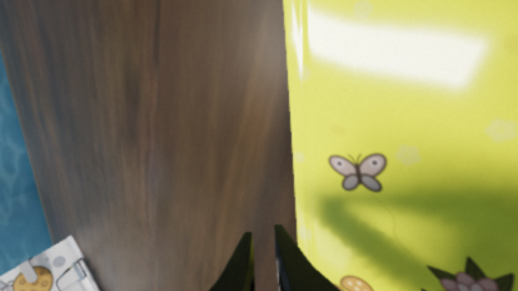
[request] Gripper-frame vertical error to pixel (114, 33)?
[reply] 3.0 in up.
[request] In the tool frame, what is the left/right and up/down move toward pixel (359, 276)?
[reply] 1.8 in right, 1.3 in down.
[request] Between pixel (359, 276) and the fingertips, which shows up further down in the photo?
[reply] Pixel (359, 276).
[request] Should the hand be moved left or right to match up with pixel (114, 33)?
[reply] Left.
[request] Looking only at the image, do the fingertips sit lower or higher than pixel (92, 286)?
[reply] Higher.
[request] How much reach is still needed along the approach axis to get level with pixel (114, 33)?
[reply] 5.3 in.
